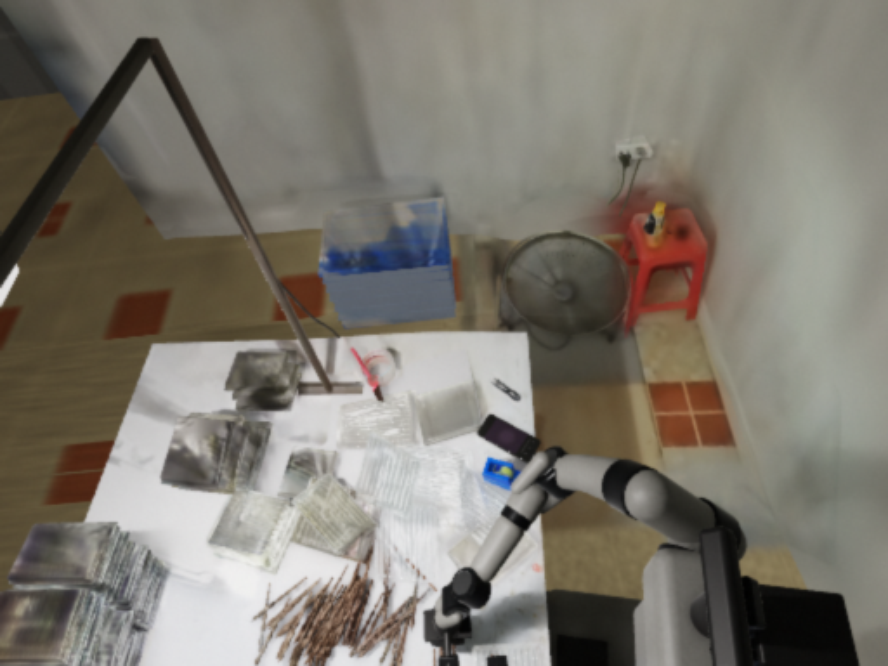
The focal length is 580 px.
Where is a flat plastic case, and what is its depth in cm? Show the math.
Position in the image: (80, 548)
Opposite edges: (62, 522), (62, 584)
Apparent span = 584 − 522 = 62 px
Actual span ≈ 13.1 cm
Distance = focal length × actual span ÷ apparent span = 580 × 13.1 ÷ 62 = 122.5 cm
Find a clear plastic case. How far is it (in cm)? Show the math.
Position in the image: (432, 410)
Opposite edges: (418, 421), (478, 404)
Apparent span = √((478 − 418)² + (421 − 404)²) = 62 px
Actual span ≈ 17.4 cm
Distance = focal length × actual span ÷ apparent span = 580 × 17.4 ÷ 62 = 162.8 cm
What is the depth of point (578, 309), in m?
2.417
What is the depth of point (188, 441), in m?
1.397
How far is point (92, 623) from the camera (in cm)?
117.0
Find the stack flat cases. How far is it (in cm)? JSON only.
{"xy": [137, 569], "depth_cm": 131.6}
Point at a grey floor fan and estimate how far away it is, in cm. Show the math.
Position in the image: (578, 274)
Opposite edges: (496, 280), (632, 286)
Apparent span = √((632 − 496)² + (286 − 280)²) = 136 px
Actual span ≈ 56.7 cm
Distance = focal length × actual span ÷ apparent span = 580 × 56.7 ÷ 136 = 241.8 cm
